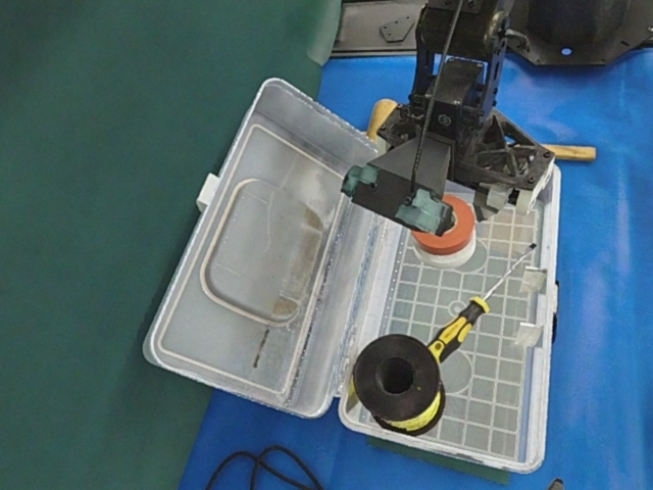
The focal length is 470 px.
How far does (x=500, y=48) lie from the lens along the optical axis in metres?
0.317

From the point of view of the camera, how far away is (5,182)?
0.344 m

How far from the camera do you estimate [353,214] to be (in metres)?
0.589

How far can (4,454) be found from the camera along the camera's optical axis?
0.367 m

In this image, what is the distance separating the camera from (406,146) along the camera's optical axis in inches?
14.23

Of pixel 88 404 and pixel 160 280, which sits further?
pixel 160 280

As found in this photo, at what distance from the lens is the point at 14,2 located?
1.104 ft

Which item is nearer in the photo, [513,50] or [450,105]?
[450,105]

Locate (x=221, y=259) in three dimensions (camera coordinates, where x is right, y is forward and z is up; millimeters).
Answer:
(-107, 484, -15)

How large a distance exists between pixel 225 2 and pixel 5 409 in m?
0.487

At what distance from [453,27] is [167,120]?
1.056ft

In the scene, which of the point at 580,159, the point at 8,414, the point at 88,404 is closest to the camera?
the point at 8,414

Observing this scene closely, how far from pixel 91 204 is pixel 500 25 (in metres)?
0.358

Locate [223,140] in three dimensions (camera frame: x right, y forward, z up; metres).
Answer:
(-0.131, 0.601, 0.133)

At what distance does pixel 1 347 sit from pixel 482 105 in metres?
0.395

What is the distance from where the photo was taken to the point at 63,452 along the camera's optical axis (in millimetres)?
418

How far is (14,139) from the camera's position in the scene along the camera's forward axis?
34.7 centimetres
